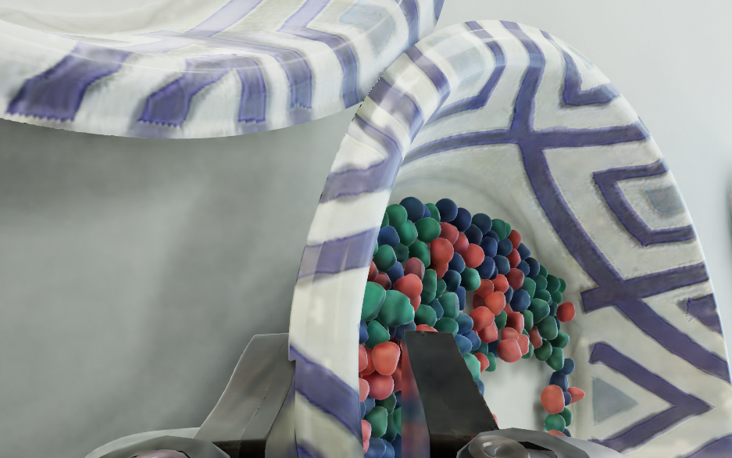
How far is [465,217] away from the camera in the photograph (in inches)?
6.18

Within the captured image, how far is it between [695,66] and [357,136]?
26.5 cm

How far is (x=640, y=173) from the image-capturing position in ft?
0.56

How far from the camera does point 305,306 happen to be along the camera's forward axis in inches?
3.40

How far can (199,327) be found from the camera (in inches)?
4.45

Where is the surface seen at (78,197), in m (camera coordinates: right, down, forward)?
(-0.045, -0.005, 0.103)

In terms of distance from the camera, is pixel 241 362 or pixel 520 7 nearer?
pixel 241 362

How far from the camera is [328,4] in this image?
111 mm

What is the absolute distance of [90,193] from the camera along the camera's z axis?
104 millimetres

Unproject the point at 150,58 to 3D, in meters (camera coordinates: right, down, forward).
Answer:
(-0.024, -0.019, 0.075)

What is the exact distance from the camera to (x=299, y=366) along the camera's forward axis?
85 millimetres

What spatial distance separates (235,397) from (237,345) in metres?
0.04

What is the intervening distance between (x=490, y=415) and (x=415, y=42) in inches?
2.68

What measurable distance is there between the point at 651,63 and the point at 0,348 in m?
0.26

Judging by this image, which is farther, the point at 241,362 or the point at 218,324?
the point at 218,324

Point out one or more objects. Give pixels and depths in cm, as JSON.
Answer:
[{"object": "stone", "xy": [553, 397], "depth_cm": 17.0}]

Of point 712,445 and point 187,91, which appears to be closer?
point 187,91

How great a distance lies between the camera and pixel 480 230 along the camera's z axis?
16.0cm
